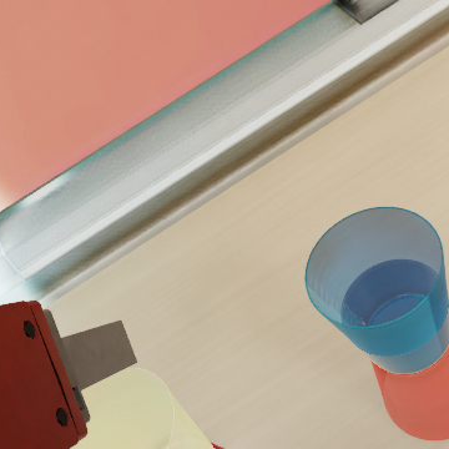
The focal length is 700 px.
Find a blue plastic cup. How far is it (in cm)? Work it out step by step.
Location: (383, 286)
Endpoints: (345, 335), (438, 235)
Size in pixels = sqrt((438 - 345)**2 + (335 - 235)**2) = 137 px
True size ~ 7.5 cm
Distance = focal length * true size / size in pixels = 700 * 7.5 / 137 = 38.3 cm
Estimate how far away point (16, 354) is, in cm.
18.3
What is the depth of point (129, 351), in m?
0.309
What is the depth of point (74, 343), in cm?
26.4
